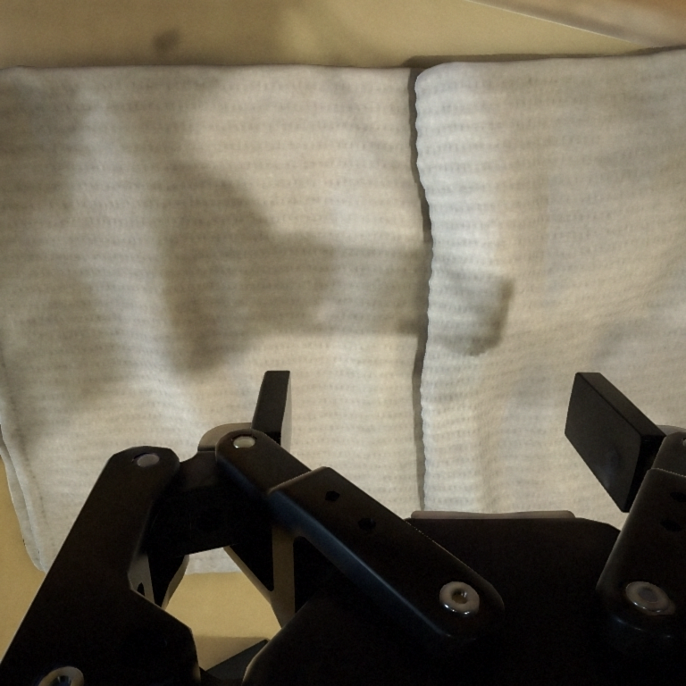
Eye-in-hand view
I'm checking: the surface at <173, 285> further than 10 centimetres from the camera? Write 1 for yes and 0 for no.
1
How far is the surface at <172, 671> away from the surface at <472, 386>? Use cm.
16.8 centimetres
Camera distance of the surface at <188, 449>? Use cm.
23.4 centimetres
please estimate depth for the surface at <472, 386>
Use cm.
21.8 centimetres
